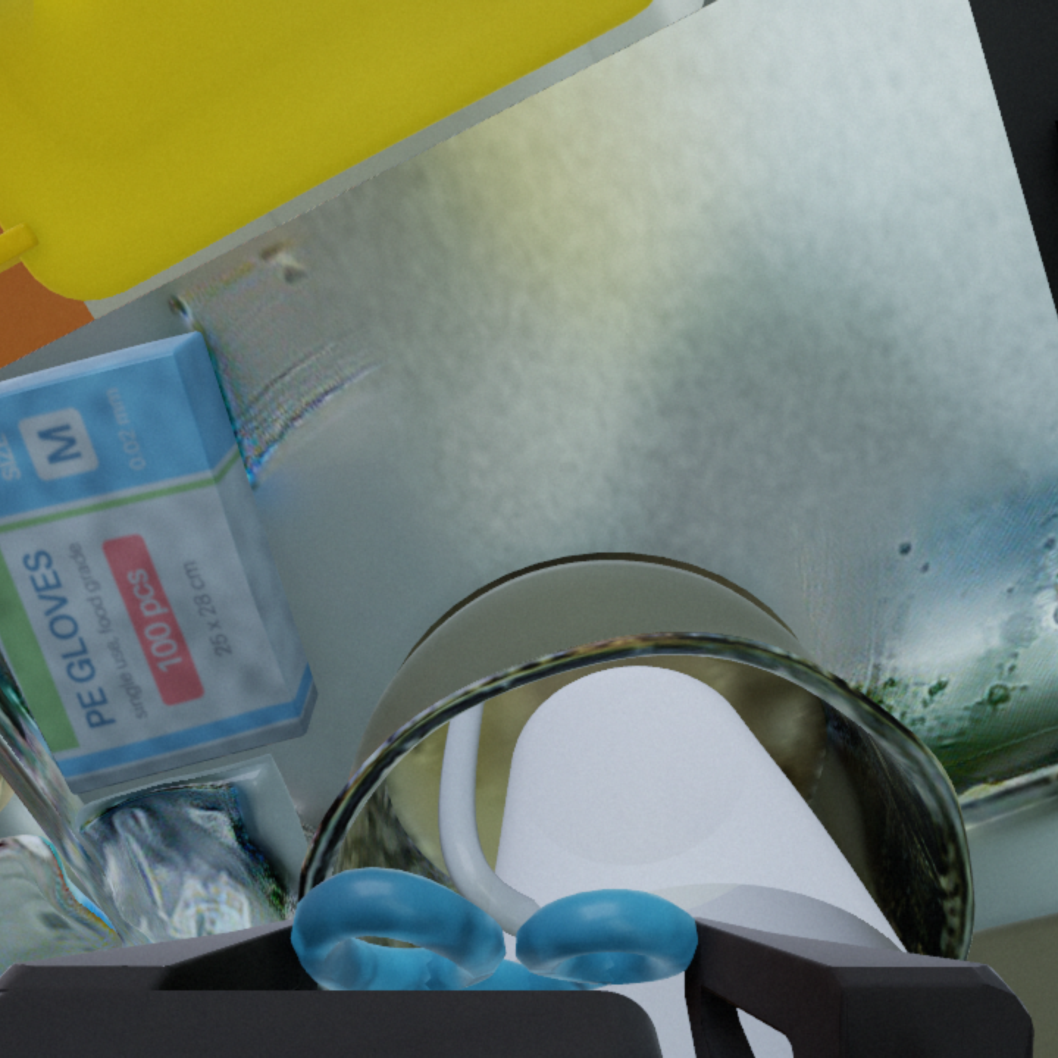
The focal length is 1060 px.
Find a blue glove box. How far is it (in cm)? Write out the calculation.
Pixel: (175, 638)
Endpoints: (48, 368), (177, 768)
Apparent span = √((177 − 48)² + (768 − 368)²) = 420 px
Physical span ≈ 16.9 cm
Distance from the camera = focal length × physical span ÷ apparent span = 1060 × 16.9 ÷ 420 = 42.7 cm
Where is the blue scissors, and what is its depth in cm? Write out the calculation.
Pixel: (589, 936)
Endpoints: (292, 928), (696, 928)
Apparent span = 696 − 292 = 404 px
Physical span ≈ 6.2 cm
Distance from the camera = focal length × physical span ÷ apparent span = 1060 × 6.2 ÷ 404 = 16.3 cm
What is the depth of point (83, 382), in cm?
38.7
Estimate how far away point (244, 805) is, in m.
0.44
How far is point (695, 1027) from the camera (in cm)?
17.5
